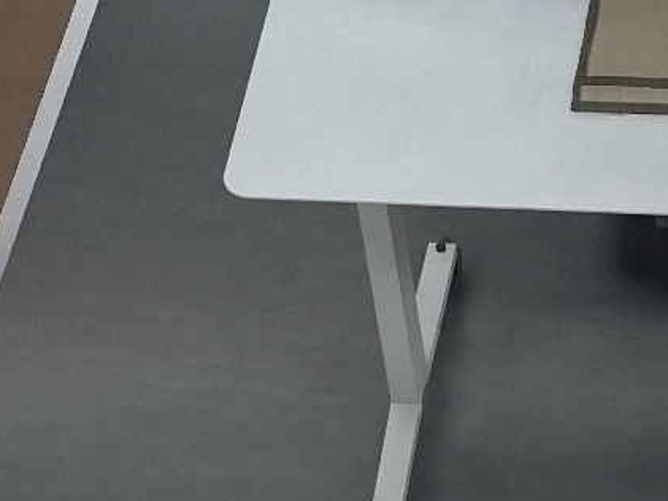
> Compute the depth of the brown towel at pixel (657, 10) in camera coordinates. (in metres) Leave out the unit.
4.46
> Checking: how far is the point at (581, 343) from my camera right now (metres)? Leave out the unit.
5.15
> If you stretched a string from the brown towel at pixel (657, 10) straight to the point at (581, 343), how long would it be (metres)? Leave out the unit.
0.82
> What's the depth of the point at (248, 132) in this frame (metres)? Leave out the unit.
4.40
> How far back from the lens is the point at (426, 83) (metres)? Leave out the unit.
4.42
